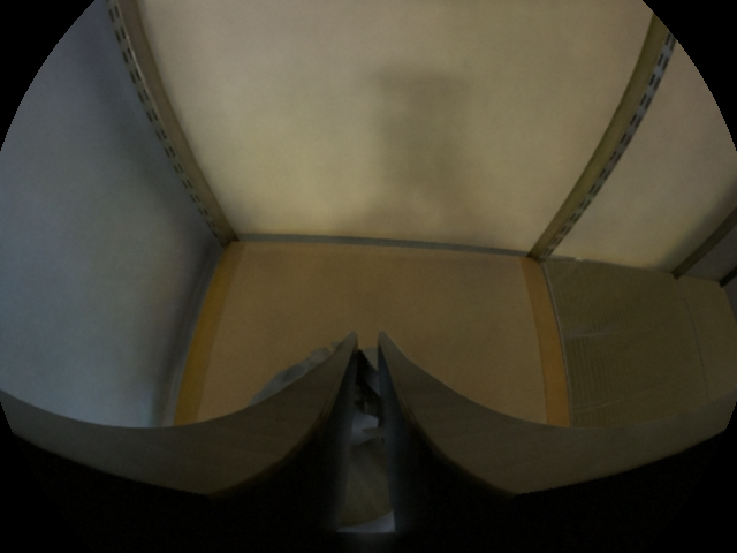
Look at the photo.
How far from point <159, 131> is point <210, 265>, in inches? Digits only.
11.6

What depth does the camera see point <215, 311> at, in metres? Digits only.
0.388

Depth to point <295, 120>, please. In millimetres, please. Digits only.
289

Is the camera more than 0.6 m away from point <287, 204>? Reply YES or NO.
NO

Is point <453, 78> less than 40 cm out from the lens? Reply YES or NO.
YES

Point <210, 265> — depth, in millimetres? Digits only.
479

